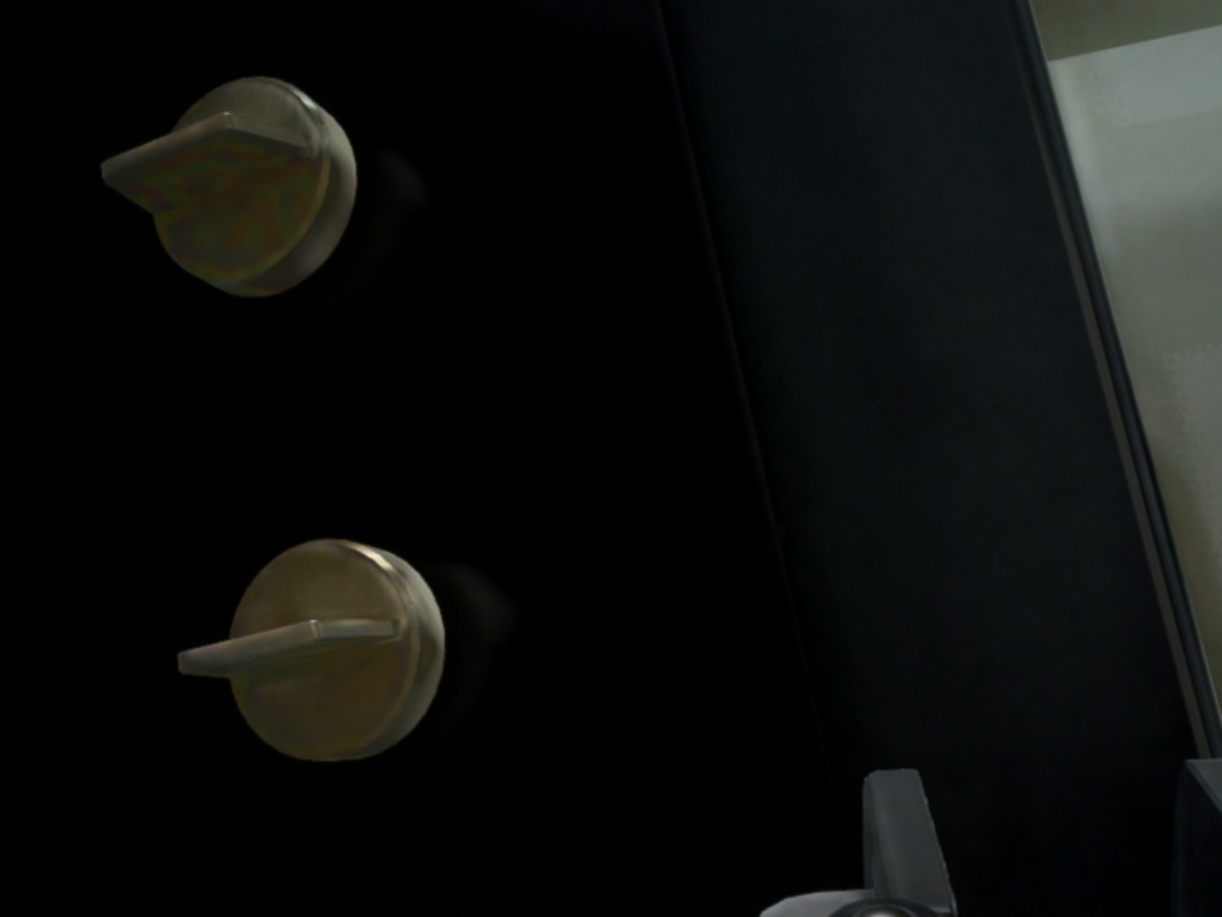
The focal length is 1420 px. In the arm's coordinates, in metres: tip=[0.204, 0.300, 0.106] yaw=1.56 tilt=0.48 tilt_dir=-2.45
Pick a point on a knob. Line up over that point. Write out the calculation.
Knob: pixel (352, 691)
Spot straight below the gripper: (1107, 807)
Error right in the picture ≈ -0.128 m
Error up in the picture ≈ 0.023 m
Picture right, in the arm's axes = (cos(yaw), sin(yaw)) = (cos(1.56), sin(1.56)) = (0.011, 1.000)
Picture up, in the arm's axes = (-sin(yaw), cos(yaw)) = (-1.000, 0.011)
Move = error right × picture right + error up × picture up = -0.128 × (0.011, 1.000) + 0.023 × (-1.000, 0.011) = (-0.024, -0.128) m
Goal = tip + move = (0.204, 0.300) + (-0.024, -0.128) = (0.180, 0.172) m
Distance to move = √((-0.024)² + (-0.128)²) = 0.130 m
Lined up before moving (within 0.02 m)? 0.130 ≥ 0.02, so no
